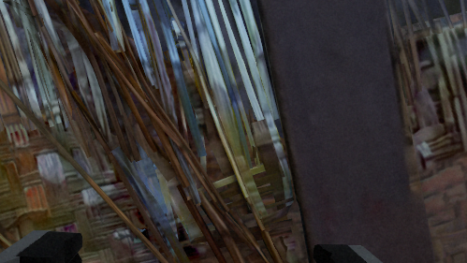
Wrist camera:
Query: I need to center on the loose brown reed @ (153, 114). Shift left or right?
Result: Left
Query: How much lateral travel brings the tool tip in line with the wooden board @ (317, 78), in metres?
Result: Right 0.158 m
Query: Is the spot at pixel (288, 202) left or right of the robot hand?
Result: Right
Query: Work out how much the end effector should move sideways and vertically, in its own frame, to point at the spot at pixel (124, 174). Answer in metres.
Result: Left 0.105 m; down 0.034 m
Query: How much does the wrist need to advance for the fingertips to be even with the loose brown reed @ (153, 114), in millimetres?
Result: 230 mm
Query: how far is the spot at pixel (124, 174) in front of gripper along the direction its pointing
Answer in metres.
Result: 0.249 m
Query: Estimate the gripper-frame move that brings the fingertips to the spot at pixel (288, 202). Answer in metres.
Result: Right 0.123 m; down 0.079 m; forward 0.266 m
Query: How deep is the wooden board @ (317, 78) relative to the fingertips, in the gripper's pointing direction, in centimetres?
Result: 25.6 cm
